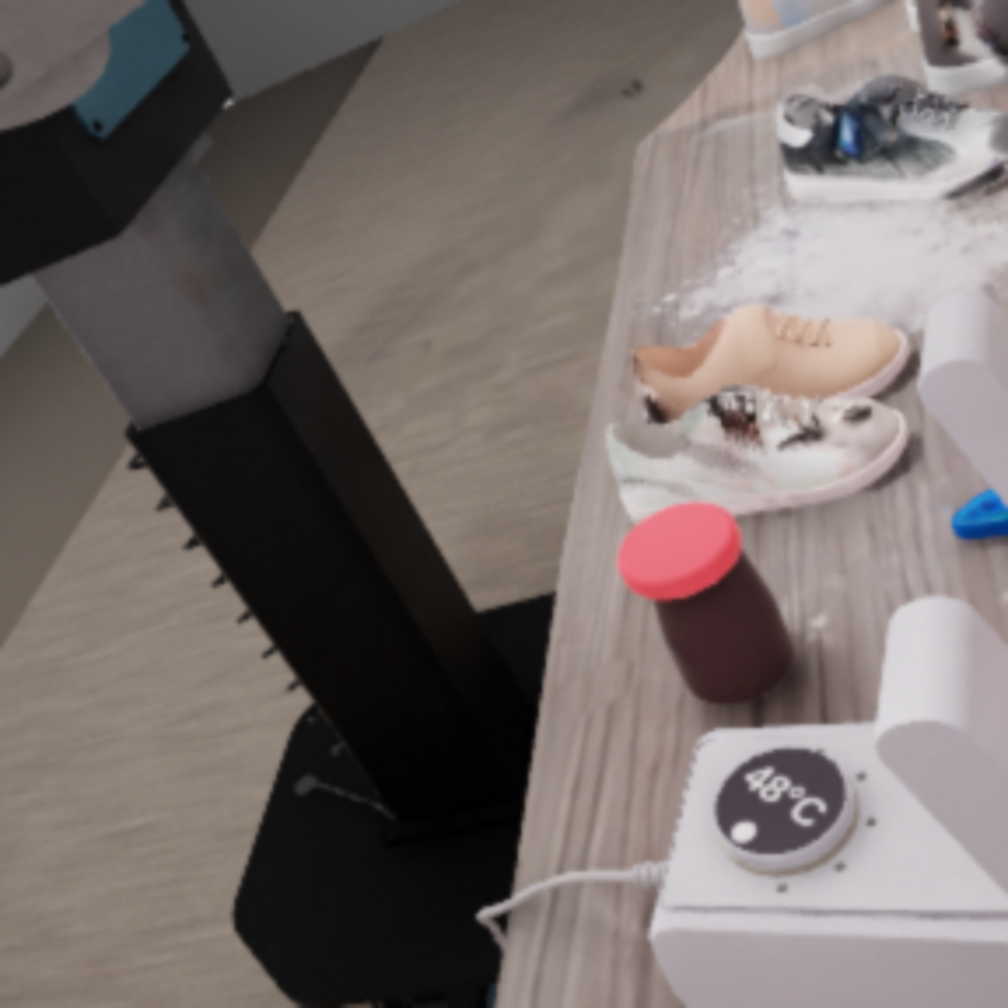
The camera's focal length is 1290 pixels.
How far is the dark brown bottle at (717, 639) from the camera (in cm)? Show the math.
Actual size ≈ 5.3 cm
Endpoints: (674, 661), (780, 608)
Apparent size = √((780 − 674)² + (661 − 608)²) = 119 px
Depth = focal length × actual size / apparent size = 1290 × 5.3 / 119 = 57.5 cm
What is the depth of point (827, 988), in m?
0.414
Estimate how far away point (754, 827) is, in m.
0.425
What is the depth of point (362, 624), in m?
1.166
